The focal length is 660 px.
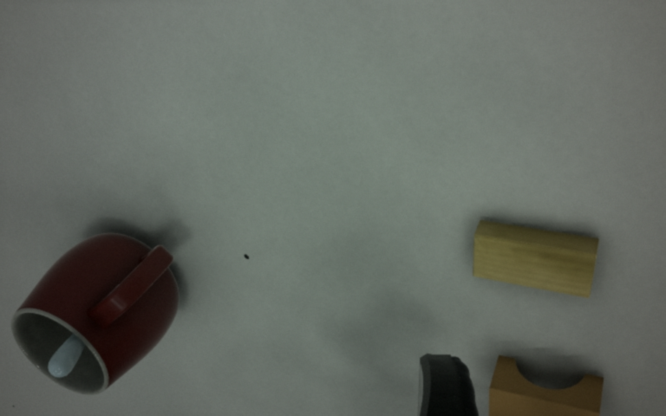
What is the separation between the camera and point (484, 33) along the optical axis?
28.5 centimetres

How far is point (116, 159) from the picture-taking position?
0.43 meters

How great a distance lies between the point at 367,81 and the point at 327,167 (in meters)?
0.06

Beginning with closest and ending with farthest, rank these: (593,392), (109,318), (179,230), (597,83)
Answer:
(597,83) < (593,392) < (109,318) < (179,230)

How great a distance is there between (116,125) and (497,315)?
258mm

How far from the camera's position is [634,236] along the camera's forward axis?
312mm

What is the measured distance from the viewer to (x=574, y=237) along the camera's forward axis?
32.1 cm

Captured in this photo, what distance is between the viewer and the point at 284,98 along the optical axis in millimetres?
347

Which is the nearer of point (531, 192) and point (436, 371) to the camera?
point (436, 371)

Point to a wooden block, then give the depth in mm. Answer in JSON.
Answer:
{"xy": [546, 259], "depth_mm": 322}

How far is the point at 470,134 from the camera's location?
1.036 ft

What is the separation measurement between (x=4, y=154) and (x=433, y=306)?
0.32 m

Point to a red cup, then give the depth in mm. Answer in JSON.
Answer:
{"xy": [110, 279], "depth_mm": 424}

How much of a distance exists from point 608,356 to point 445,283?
0.10 metres

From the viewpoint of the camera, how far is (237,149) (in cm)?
38.1

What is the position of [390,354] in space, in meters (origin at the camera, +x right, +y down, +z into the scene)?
(0.038, 0.096, 0.430)

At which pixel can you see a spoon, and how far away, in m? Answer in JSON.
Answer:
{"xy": [61, 362], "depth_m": 0.371}

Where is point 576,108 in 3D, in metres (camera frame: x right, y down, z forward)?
(0.107, -0.044, 0.288)

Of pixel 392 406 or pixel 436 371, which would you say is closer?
pixel 436 371

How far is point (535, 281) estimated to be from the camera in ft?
1.09
